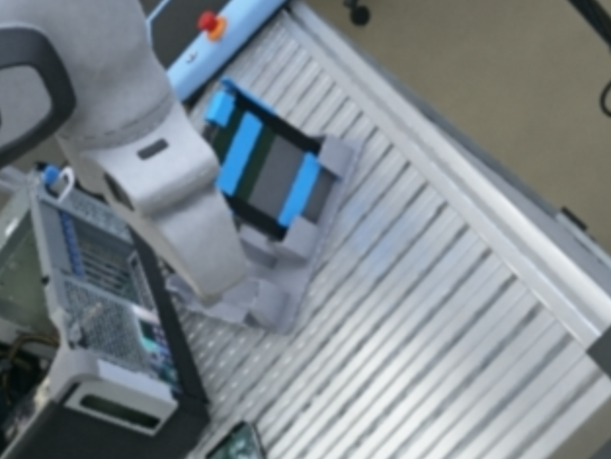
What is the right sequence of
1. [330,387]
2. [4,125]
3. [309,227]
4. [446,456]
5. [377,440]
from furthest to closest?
1. [309,227]
2. [330,387]
3. [377,440]
4. [446,456]
5. [4,125]

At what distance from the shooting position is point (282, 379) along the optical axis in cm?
86.0

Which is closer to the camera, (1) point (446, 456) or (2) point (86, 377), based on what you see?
(1) point (446, 456)

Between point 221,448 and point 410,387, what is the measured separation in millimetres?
227

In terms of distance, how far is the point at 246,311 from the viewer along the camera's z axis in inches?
36.27

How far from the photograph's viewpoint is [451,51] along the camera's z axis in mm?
2246

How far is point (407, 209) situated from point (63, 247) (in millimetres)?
417

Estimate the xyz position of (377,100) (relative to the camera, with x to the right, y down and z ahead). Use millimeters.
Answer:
(79, -139, 968)

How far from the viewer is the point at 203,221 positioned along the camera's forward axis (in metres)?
0.579

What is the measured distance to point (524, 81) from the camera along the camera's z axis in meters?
2.009

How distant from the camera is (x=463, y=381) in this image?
2.285ft

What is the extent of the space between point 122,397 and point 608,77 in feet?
4.477

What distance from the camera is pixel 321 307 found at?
0.877 m

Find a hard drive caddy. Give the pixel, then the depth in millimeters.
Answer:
(256,188), 868 millimeters

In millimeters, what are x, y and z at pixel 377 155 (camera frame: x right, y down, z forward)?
(74, -75, 905)

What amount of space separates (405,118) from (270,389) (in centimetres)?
30.7

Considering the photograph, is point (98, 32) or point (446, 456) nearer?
point (98, 32)

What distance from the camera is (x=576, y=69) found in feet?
6.256
